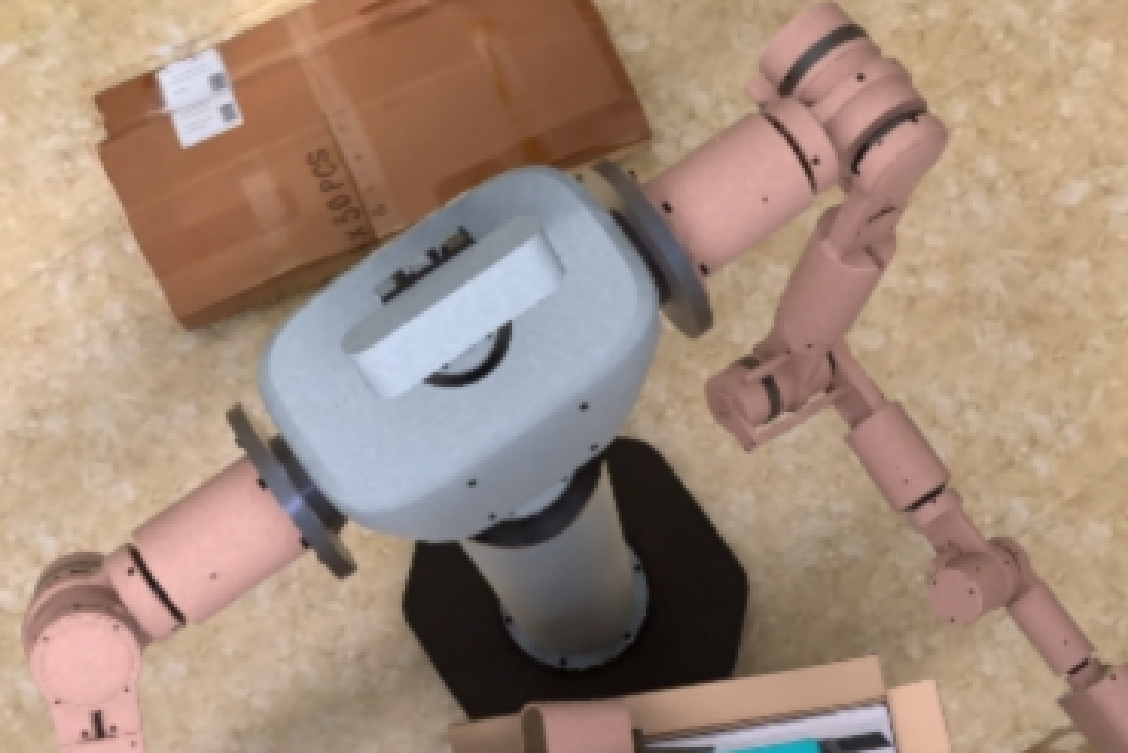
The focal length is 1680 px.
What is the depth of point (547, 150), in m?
2.52
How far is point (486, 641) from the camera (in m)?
2.40
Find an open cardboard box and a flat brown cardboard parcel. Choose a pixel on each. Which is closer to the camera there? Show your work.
Open cardboard box: at (663, 724), depth ≈ 174.3 cm
Flat brown cardboard parcel: at (528, 56), depth ≈ 255.4 cm
Compare the depths: 174.3 < 255.4
Answer: open cardboard box
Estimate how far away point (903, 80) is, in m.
1.35
